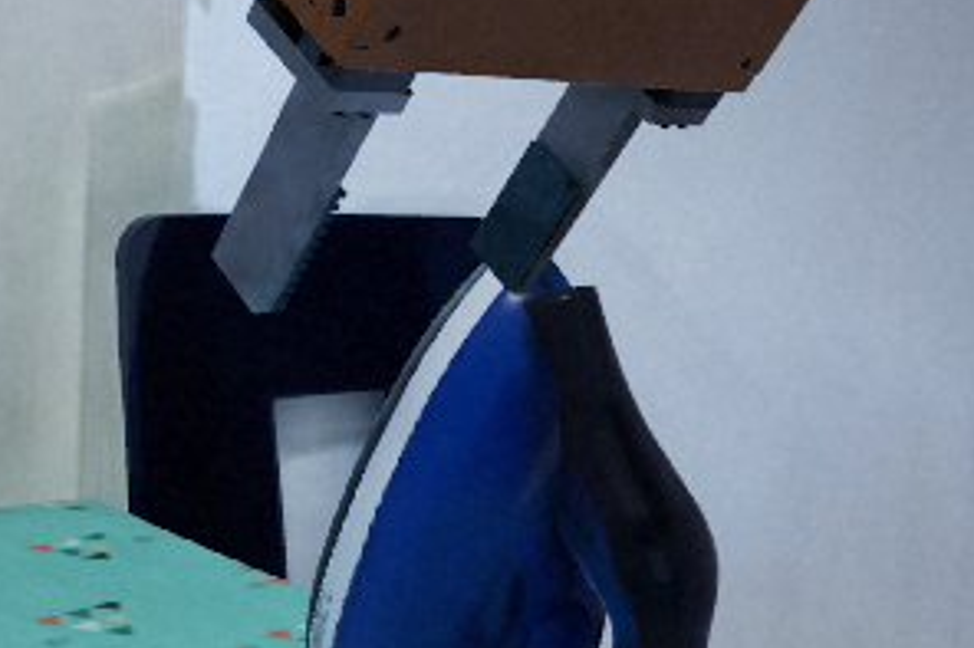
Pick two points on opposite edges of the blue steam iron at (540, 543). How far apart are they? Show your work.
Physical size ≈ 13.3 cm
Endpoints: (329, 532), (717, 553)
Apparent size = √((717 − 329)² + (553 − 532)²) = 389 px
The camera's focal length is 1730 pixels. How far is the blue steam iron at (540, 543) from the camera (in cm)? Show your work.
Distance from the camera = focal length × physical size / apparent size = 1730 × 13.3 / 389 = 59.1 cm
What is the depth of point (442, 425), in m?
0.590
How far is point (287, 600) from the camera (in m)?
1.048
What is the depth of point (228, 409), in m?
1.389
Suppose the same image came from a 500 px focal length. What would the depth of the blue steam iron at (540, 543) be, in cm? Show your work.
Distance from the camera = focal length × physical size / apparent size = 500 × 13.3 / 389 = 17.1 cm
